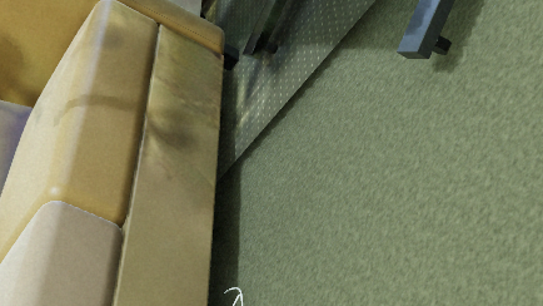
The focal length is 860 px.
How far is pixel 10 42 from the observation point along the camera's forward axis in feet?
7.795

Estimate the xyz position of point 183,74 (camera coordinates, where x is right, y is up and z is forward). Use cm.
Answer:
(-23.0, 20.4, 223.4)

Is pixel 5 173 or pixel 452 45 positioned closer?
pixel 452 45

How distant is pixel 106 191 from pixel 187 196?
0.213 m

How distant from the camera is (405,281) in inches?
53.59

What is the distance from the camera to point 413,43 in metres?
1.479

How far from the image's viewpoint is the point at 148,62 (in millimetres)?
2168

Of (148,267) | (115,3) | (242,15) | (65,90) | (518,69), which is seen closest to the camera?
(518,69)

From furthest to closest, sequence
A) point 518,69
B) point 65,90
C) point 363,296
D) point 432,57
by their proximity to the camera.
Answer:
point 65,90 → point 432,57 → point 363,296 → point 518,69

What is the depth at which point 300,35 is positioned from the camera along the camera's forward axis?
2.129 meters

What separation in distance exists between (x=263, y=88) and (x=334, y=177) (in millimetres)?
552

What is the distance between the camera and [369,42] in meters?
1.828

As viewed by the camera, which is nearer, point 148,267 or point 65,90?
point 148,267

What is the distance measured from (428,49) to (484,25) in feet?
0.343

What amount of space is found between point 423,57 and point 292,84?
612 mm

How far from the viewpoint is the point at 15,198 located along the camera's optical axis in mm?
1934

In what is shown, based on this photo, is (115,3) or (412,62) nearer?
(412,62)

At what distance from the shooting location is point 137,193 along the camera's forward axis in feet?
6.087

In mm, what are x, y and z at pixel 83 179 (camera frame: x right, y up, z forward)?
(-393, -56, 1779)

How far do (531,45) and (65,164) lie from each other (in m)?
0.961

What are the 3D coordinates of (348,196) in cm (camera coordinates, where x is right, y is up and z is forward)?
(14.5, -8.1, 163.1)

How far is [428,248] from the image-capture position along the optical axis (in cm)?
134.6

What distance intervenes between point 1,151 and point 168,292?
0.884 meters
